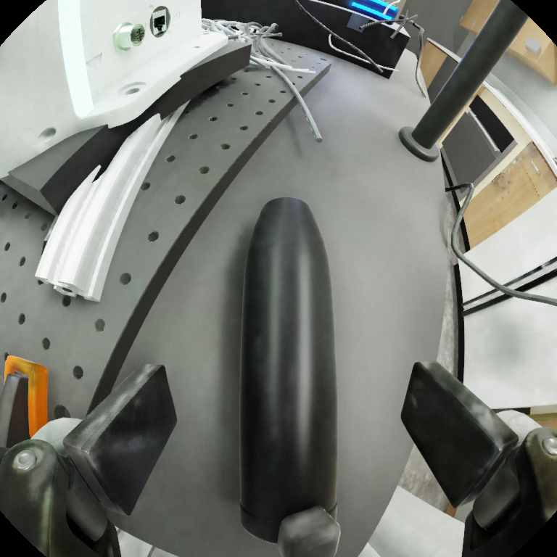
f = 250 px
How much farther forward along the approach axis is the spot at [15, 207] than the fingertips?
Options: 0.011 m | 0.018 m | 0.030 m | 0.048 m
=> 0.048 m
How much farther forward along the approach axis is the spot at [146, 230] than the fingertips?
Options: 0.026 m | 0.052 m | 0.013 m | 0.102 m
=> 0.052 m
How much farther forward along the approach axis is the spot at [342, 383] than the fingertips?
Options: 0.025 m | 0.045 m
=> 0.045 m
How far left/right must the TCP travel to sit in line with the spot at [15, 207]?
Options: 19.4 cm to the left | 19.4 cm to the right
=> 19.4 cm to the left
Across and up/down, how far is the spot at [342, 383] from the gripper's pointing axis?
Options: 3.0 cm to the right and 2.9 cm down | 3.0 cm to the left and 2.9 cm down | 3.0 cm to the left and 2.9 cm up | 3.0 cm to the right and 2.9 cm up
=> 3.0 cm to the right and 2.9 cm down
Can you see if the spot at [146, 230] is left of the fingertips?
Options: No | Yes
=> Yes
